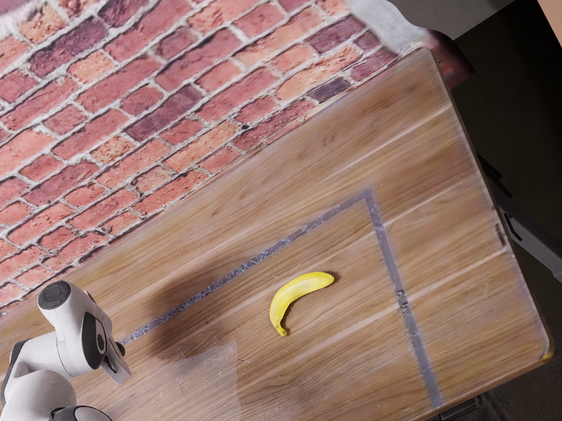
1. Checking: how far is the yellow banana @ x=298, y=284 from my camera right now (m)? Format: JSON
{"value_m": 2.09}
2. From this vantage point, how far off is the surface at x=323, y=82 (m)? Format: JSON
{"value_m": 2.22}
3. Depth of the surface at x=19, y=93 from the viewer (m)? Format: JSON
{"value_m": 2.09}
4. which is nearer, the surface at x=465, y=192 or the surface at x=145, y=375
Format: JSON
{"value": "surface at x=465, y=192"}
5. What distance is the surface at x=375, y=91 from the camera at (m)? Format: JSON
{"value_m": 2.21}
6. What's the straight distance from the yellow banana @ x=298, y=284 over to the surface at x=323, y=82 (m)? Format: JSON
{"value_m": 0.44}
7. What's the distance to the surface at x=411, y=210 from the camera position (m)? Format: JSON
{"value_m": 2.04}
